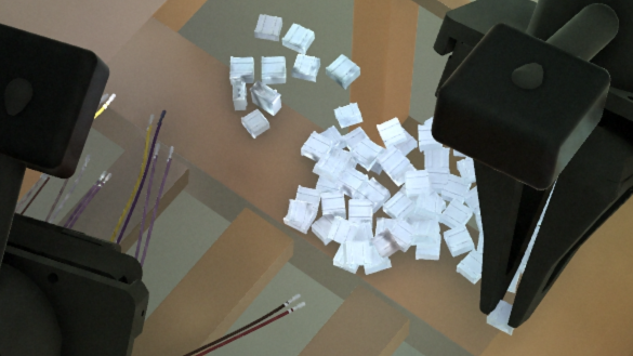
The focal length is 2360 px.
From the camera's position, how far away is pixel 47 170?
2.558 ft

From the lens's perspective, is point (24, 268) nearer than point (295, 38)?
Yes

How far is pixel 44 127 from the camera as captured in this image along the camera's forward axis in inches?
30.47

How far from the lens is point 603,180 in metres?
0.782

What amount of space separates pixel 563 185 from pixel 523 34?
2.87 inches

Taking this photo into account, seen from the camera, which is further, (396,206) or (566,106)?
(396,206)

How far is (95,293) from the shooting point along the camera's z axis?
0.800 m

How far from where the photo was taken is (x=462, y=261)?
90.8 centimetres

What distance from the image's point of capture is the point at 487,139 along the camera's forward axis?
0.717 m

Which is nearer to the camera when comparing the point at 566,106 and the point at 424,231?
the point at 566,106

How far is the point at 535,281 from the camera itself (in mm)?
819

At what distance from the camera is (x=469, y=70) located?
72.3 cm

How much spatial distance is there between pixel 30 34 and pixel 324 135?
187 millimetres

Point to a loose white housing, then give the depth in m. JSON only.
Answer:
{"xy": [239, 105], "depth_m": 0.949}

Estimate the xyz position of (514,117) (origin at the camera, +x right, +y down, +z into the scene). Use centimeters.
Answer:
(6.0, -1.8, 71.1)

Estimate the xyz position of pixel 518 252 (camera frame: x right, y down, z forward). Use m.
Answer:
(0.072, 0.027, 0.842)

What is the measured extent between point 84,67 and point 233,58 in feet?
0.617

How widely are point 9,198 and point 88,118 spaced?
0.037m
